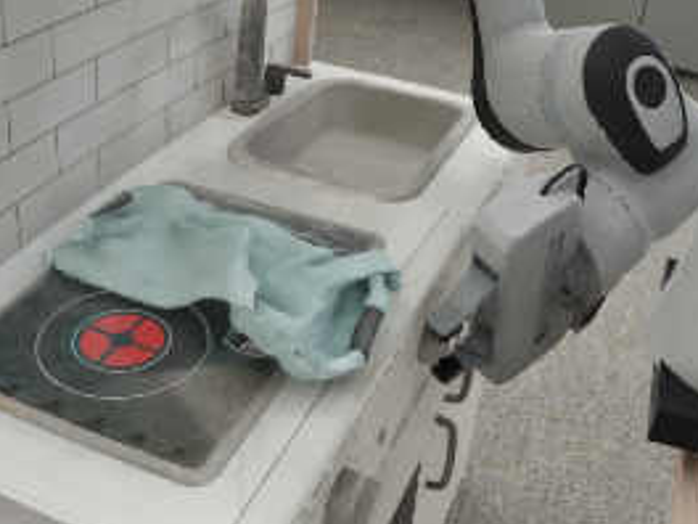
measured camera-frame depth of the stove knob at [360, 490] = 47.3 cm
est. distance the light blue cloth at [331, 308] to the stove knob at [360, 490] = 10.9 cm
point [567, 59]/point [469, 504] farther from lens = point [469, 504]
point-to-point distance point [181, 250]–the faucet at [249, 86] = 17.0 cm
